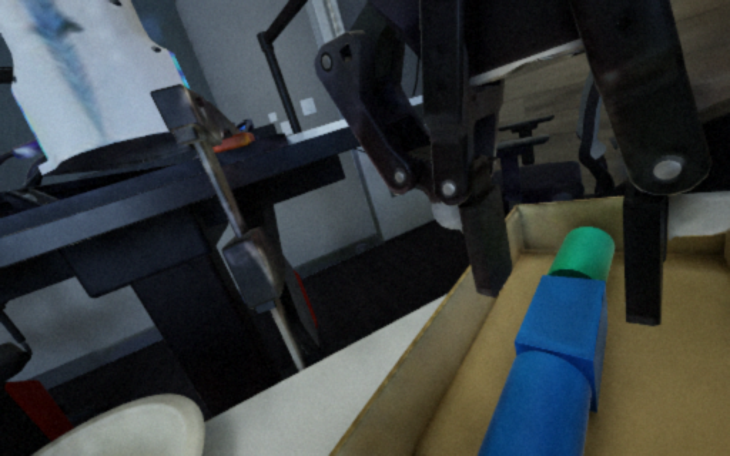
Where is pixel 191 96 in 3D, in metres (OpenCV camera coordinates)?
(-0.091, -0.069, 0.155)

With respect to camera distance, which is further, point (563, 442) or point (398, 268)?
point (398, 268)

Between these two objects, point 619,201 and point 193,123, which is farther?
point 619,201

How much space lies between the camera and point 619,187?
3.557ft

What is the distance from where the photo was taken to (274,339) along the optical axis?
1606 mm

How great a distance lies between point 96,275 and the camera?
234 millimetres

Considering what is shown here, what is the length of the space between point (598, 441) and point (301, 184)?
265 mm

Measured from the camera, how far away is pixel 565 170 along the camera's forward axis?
118.6 centimetres

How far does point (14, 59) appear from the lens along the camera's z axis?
0.264 meters

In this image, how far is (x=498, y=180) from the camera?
130.2 cm

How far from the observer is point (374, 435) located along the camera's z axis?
0.113 meters

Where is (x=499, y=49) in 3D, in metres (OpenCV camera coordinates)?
(0.033, -0.044, 0.072)

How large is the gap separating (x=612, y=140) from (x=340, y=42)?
1302mm

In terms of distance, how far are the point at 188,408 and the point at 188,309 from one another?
11.6cm

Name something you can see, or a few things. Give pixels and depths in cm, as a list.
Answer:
- long blue block (561, 315): 14.1 cm

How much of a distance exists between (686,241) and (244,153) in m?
0.313

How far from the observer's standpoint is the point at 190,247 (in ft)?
0.826

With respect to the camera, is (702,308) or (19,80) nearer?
(702,308)
